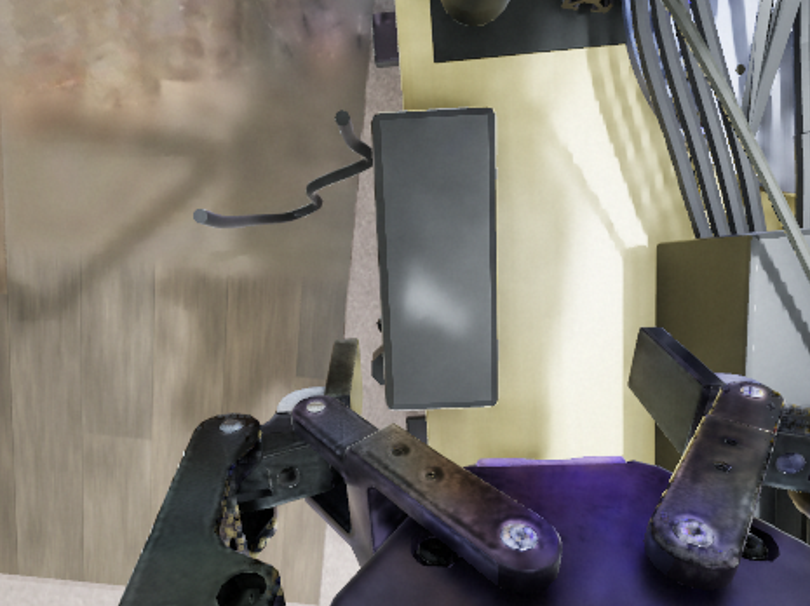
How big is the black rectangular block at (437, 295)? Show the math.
True size ≈ 15.7 cm
Opposite edges: (433, 109), (440, 408)
Size in the image = √((440 - 433)² + (408 - 109)²) = 299 px
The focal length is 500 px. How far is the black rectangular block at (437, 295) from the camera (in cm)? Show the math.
Distance = focal length × true size / size in the image = 500 × 15.7 / 299 = 26.3 cm
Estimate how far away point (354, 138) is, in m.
0.349
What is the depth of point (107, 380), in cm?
107.1
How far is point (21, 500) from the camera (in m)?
1.125
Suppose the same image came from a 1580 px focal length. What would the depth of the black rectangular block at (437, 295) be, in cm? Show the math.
Distance = focal length × true size / size in the image = 1580 × 15.7 / 299 = 83.0 cm
